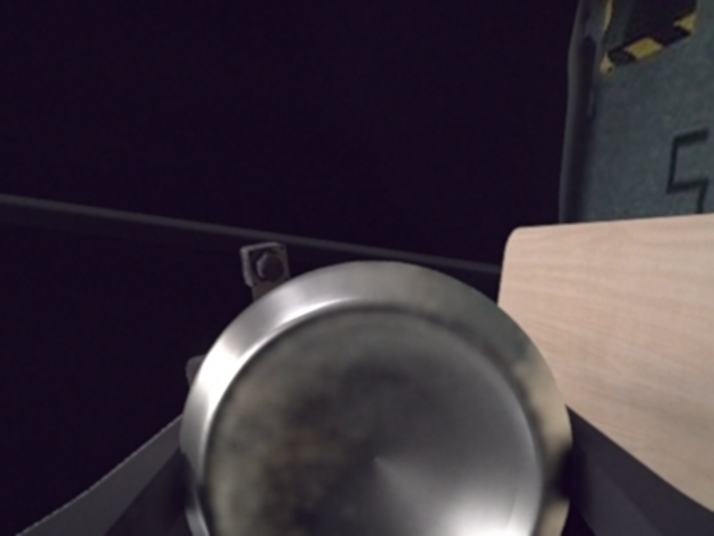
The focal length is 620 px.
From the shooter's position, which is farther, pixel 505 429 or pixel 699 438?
pixel 699 438

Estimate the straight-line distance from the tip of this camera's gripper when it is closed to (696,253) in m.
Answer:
0.367

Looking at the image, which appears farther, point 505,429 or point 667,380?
point 667,380

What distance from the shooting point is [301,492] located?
0.088 m

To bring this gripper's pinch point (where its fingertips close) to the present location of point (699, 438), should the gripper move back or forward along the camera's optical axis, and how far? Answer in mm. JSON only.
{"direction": "forward", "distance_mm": 272}

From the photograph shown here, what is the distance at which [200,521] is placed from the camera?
3.24 inches

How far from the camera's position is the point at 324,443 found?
8.9cm

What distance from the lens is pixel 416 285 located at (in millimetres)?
85

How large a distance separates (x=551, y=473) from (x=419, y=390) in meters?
0.020

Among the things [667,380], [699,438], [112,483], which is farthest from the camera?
[667,380]

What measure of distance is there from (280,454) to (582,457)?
4.1cm

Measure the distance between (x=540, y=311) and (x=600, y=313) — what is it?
9.4cm

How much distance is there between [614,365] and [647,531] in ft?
1.436

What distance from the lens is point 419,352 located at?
85mm

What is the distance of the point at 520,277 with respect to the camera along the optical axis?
63.5 centimetres

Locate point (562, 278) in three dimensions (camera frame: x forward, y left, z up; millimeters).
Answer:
(557, -184, -9)

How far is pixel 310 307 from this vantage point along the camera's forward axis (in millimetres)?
82

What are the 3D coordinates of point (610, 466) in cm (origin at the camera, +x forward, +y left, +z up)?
(7.9, -3.2, -2.5)

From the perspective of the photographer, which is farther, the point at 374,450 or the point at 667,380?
the point at 667,380

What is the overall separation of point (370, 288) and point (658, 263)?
16.19 inches

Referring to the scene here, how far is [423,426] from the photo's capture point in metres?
0.088

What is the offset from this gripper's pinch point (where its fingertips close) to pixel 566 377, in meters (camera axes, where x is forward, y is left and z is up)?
(0.420, -0.175, -0.065)

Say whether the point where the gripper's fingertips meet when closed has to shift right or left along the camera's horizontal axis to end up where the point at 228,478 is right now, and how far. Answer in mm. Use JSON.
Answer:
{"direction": "left", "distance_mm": 21}

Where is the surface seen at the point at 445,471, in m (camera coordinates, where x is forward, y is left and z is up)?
(0.088, -0.012, -0.029)

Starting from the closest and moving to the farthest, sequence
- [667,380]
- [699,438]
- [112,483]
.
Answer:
1. [112,483]
2. [699,438]
3. [667,380]

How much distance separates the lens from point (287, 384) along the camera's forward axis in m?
0.086
